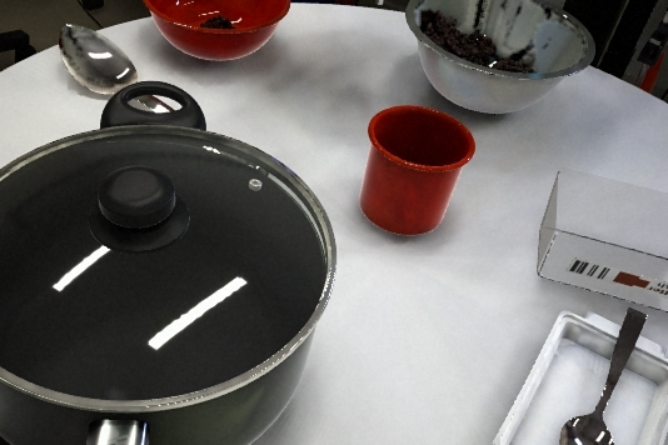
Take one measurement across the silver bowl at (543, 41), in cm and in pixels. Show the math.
Real size ≈ 17.5 cm
Edge pixels: (420, 56), (594, 56)
Size in the image = 594 - 420 = 174 px
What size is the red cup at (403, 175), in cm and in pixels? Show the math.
Real size ≈ 11.5 cm
Edge pixels: (378, 227), (435, 110)
Size in the image = sqrt((435 - 378)^2 + (227 - 110)^2) = 130 px
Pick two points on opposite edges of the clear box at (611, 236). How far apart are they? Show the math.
Real size ≈ 10.2 cm
Edge pixels: (598, 292), (625, 182)
Size in the image = sqrt((625 - 598)^2 + (292 - 182)^2) = 113 px
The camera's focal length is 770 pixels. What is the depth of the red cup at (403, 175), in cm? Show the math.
Distance = focal length * real size / size in the image = 770 * 11.5 / 130 = 68.1 cm
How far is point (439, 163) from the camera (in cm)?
70.5
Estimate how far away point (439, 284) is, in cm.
65.3
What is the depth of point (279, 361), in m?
0.436
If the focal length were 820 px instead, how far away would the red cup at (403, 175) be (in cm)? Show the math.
Distance = focal length * real size / size in the image = 820 * 11.5 / 130 = 72.5 cm
